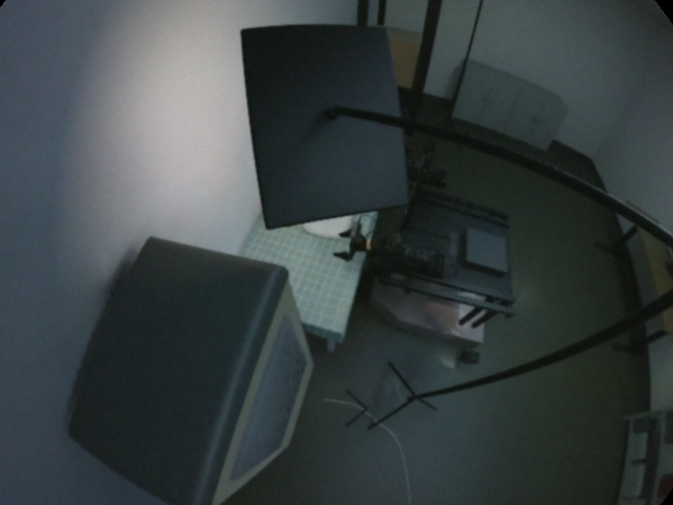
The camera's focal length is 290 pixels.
Input: Which object, pixel column 348, row 70 or the dark grey box near column 187, row 420, has more distance to the camera? Answer in JSON.
Output: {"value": "pixel column 348, row 70"}
Input: Pixel column 479, row 305 or pixel column 289, row 161: which one is farther away from the camera? Answer in JSON.
Output: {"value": "pixel column 479, row 305"}
Input: I need to know if pixel column 458, row 274 is closer than 80 inches to the camera. Answer in JSON.
Output: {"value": true}
Input: Farther one, pixel column 326, row 282 or pixel column 74, row 129? Answer in JSON.
Output: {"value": "pixel column 326, row 282"}
Input: Between the dark grey box near column 187, row 420 and pixel column 326, row 282, how far is it (inches)? Answer in JSON.
Output: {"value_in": 38.4}
